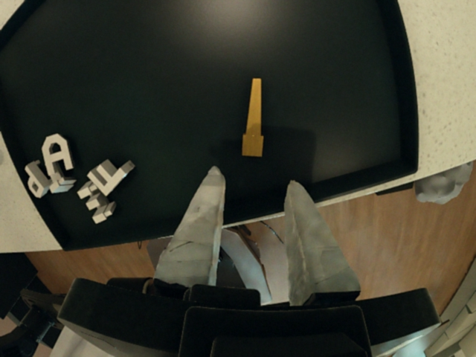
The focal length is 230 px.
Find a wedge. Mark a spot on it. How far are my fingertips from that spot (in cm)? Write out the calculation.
Where the fingertips would meet: pixel (254, 180), depth ≈ 11.6 cm
Wedge: pixel (255, 138), depth ≈ 14.3 cm
Ahead = object depth - fingertip depth = 14.3 - 11.6 = 2.7 cm
Right of the fingertips ≈ 0.3 cm
Down from the fingertips ≈ -2.7 cm
Total distance = √(ahead² + right² + down²) = √(2.7² + 0.3² + (-2.7)²) = 3.8 cm
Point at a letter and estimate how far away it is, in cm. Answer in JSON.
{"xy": [51, 158], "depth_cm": 13.7}
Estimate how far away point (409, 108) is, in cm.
12.1
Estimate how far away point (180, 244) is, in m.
0.07
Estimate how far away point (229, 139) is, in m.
0.15
